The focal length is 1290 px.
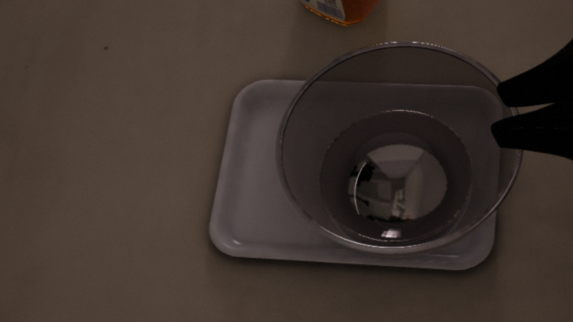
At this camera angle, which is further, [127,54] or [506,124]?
[127,54]

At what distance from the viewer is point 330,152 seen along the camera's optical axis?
3.767 ft

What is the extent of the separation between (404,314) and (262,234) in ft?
0.507

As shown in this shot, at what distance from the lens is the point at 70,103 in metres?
1.311

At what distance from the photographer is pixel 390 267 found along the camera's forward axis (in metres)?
1.159

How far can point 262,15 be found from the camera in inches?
52.45

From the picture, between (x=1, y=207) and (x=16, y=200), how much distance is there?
0.016 metres

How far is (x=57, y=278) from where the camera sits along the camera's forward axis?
120.6cm

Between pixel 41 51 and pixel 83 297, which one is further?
pixel 41 51

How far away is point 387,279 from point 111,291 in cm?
25.5

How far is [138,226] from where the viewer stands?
1.222 meters

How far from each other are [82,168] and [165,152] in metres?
0.083

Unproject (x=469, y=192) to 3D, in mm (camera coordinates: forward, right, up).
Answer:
(1100, 156, -27)

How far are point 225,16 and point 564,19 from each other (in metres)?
0.344

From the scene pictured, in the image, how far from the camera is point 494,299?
1128 millimetres

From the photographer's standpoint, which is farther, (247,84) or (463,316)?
(247,84)

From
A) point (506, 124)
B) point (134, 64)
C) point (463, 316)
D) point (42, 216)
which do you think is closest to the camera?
point (506, 124)

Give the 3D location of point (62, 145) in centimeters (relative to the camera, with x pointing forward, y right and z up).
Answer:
(128.5, -22.3, 1.6)

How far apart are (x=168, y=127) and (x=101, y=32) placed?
5.84 inches

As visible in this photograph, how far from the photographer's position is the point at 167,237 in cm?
121.1

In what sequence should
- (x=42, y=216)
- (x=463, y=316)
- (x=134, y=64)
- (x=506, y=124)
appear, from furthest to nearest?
(x=134, y=64), (x=42, y=216), (x=463, y=316), (x=506, y=124)

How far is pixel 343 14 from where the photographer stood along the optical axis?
4.219ft

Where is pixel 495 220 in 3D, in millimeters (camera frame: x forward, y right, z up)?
(1156, 187, -53)
